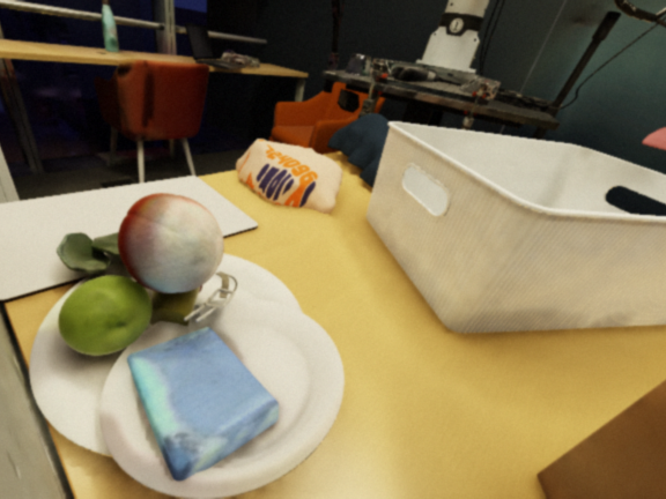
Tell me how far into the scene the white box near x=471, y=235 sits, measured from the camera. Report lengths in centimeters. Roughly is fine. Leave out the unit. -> 34
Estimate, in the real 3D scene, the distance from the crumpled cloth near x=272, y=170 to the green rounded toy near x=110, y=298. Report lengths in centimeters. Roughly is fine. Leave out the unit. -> 38
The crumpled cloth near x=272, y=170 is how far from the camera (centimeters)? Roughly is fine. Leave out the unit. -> 54
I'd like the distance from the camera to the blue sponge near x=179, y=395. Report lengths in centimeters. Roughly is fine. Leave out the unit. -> 20
